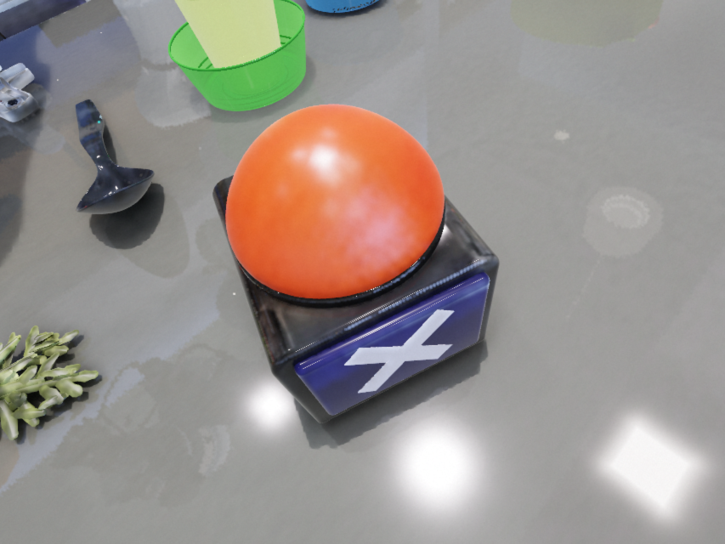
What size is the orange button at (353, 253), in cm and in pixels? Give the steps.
Real size ≈ 12.1 cm
Endpoints: (282, 117), (416, 374)
Size in pixels = √((416 − 282)² + (374 − 117)²) = 290 px
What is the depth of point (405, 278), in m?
0.152
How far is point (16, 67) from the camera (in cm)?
42.5
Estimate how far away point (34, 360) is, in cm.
23.4
